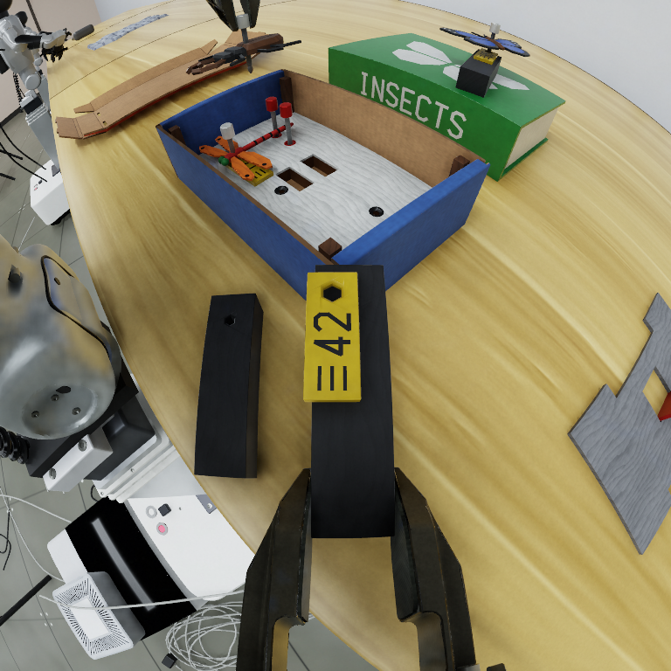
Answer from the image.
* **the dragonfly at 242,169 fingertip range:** 8.4 inches
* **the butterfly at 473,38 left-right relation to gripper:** Right
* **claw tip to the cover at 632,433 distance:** 7.9 inches
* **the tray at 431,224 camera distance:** 6.7 inches
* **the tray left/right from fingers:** 1.9 inches right
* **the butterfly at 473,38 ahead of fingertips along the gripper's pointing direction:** 10.3 inches
